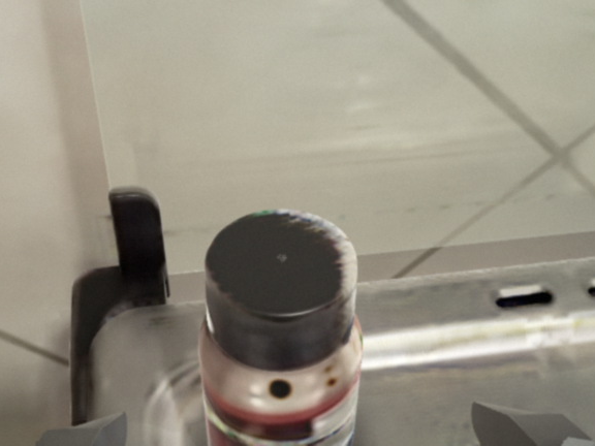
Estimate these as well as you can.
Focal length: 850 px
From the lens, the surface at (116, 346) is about thirty-three centimetres away.
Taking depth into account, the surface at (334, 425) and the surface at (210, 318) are five centimetres apart.
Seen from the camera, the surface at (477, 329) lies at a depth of thirty-five centimetres.
